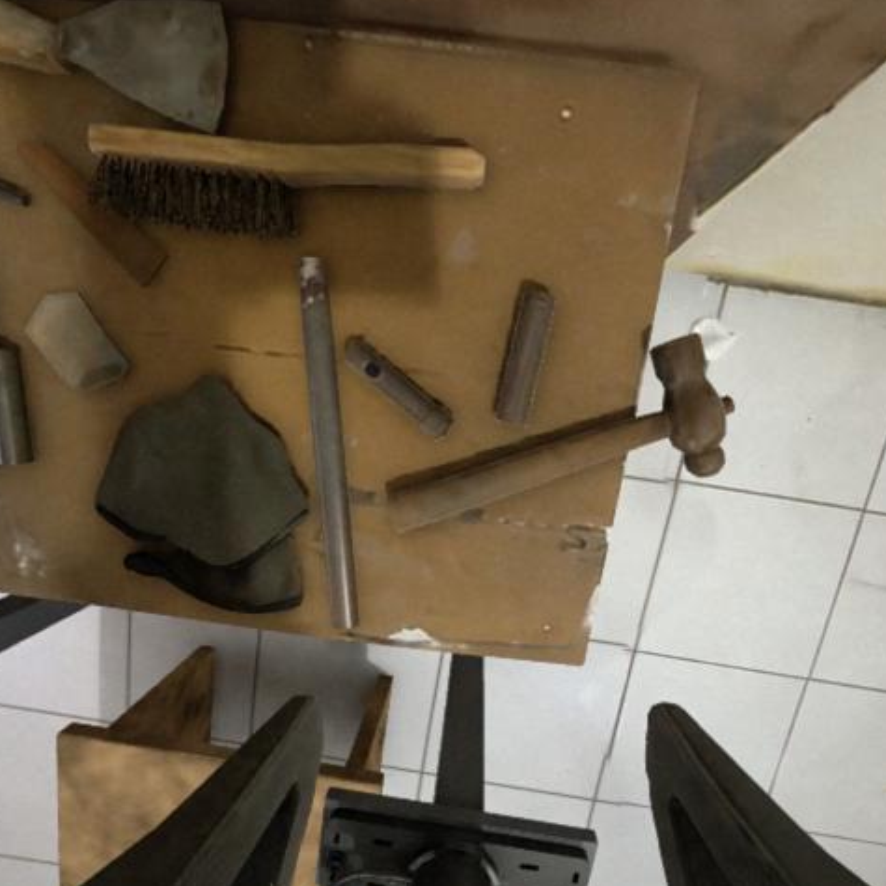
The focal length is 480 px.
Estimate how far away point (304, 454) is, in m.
0.308
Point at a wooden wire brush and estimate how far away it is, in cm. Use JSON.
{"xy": [262, 181], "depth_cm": 25.6}
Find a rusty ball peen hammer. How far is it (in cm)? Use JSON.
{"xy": [698, 413], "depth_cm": 26.7}
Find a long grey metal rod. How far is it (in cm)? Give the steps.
Pixel: (319, 308)
Opposite edges: (310, 257), (345, 628)
Span in pixels = √((345 − 310)² + (628 − 257)²) = 373 px
Physical span ≈ 23.5 cm
Distance = focal length × physical span ÷ span in pixels = 480 × 23.5 ÷ 373 = 30.2 cm
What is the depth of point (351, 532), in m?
0.317
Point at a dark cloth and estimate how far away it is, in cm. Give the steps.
Pixel: (221, 459)
Opposite edges: (151, 403), (256, 613)
Span in pixels = √((256 − 151)² + (613 − 403)²) = 235 px
Physical span ≈ 15.0 cm
Distance = focal length × physical span ÷ span in pixels = 480 × 15.0 ÷ 235 = 30.6 cm
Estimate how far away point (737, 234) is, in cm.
53.5
